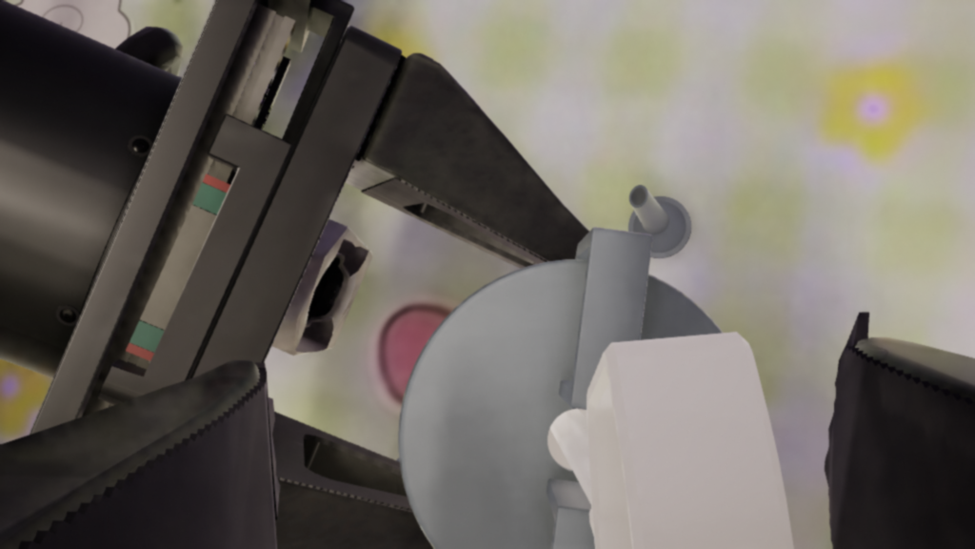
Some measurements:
Input: How far past the fingertips, in the pointing direction, is the point at (328, 475)?
Output: 0.113m.
Input: How far past the fingertips, in the pointing direction, is the point at (473, 198)?
Output: 0.099m.
Input: How far past the fingertips, in the pointing direction, is the point at (643, 289)?
Output: 0.050m.
